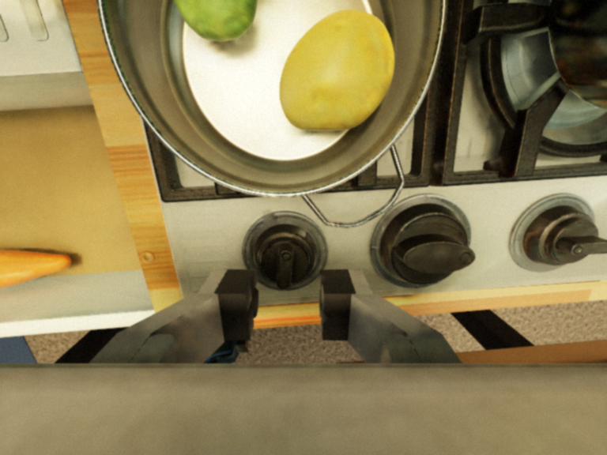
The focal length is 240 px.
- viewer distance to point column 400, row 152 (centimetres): 13.0
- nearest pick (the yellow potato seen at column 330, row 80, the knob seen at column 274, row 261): yellow potato
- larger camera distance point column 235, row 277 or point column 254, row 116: point column 254, row 116
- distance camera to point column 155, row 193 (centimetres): 14.2
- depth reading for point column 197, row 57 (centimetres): 9.6
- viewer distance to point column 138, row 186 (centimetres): 14.1
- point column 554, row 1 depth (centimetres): 9.2
